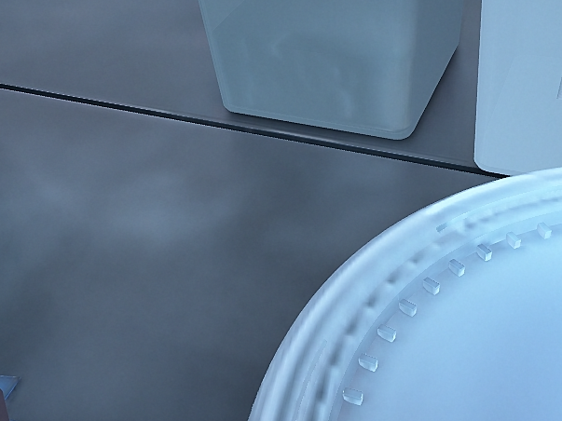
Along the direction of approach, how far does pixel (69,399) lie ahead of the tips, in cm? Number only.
30.1
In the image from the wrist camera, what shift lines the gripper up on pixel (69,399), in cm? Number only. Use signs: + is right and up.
[-17.0, -24.6]
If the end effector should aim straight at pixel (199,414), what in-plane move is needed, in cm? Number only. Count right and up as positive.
[-7.5, -24.3]
